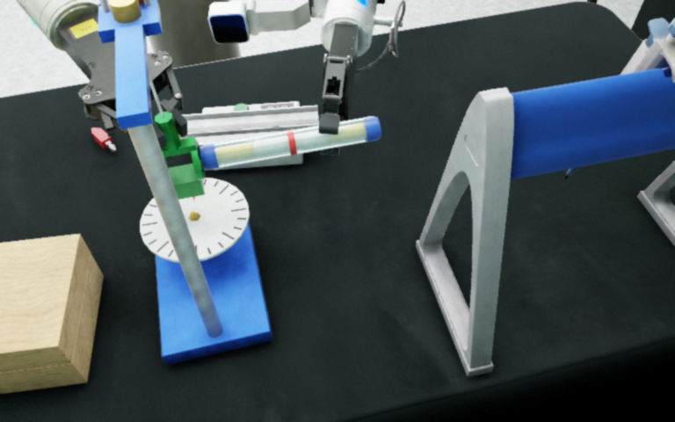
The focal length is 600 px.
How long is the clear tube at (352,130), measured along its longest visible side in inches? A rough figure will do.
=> The longest measurement of the clear tube at (352,130) is around 7 inches.
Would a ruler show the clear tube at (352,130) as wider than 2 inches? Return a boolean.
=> False
